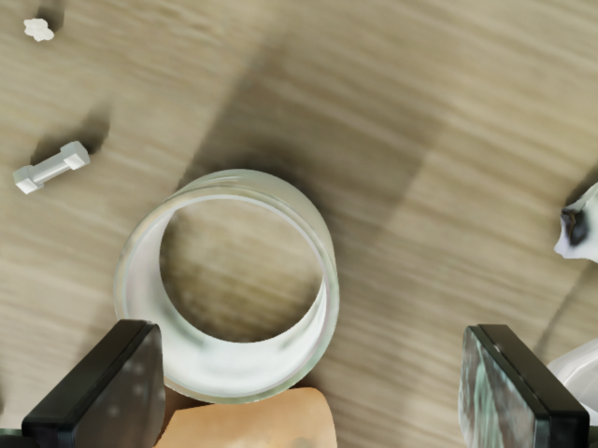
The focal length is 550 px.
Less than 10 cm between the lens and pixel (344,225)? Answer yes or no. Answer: No.
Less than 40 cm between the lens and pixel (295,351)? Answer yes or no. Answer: Yes.
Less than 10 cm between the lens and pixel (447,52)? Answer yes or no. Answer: No.
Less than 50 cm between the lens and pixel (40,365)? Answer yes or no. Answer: Yes.
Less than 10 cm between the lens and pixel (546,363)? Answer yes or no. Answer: No.
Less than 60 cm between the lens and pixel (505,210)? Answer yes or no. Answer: Yes.
